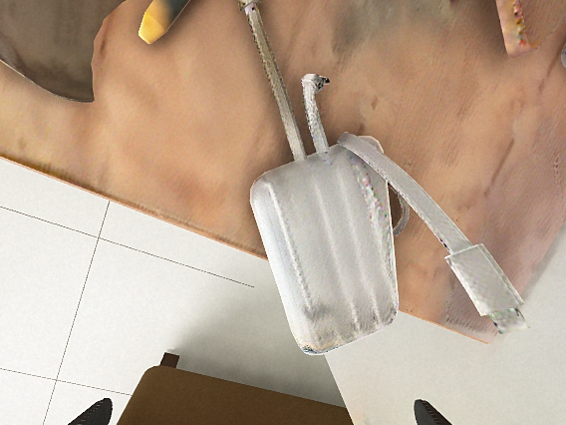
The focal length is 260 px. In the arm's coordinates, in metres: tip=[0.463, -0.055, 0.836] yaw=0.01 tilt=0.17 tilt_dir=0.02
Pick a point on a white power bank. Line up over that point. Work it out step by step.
White power bank: at (319, 258)
Spot straight below the gripper: (238, 181)
Error right in the picture ≈ 0.030 m
Error up in the picture ≈ 0.024 m (measured parallel to the ground, though from here the point appears below the landing spot)
Picture right, in the arm's axes = (cos(yaw), sin(yaw)) = (cos(0.01), sin(0.01)) = (1.000, 0.010)
Picture up, in the arm's axes = (-sin(yaw), cos(yaw)) = (-0.010, 1.000)
Move = error right × picture right + error up × picture up = 0.030 × (1.000, 0.010) + 0.024 × (-0.010, 1.000) = (0.030, 0.024) m
Target = tip + move = (0.463, -0.055) + (0.030, 0.024) = (0.493, -0.031) m
Length of the move = √(0.030² + 0.024²) = 0.038 m
Lined up to begin with (within 0.02 m)? 0.038 ≥ 0.02, so no
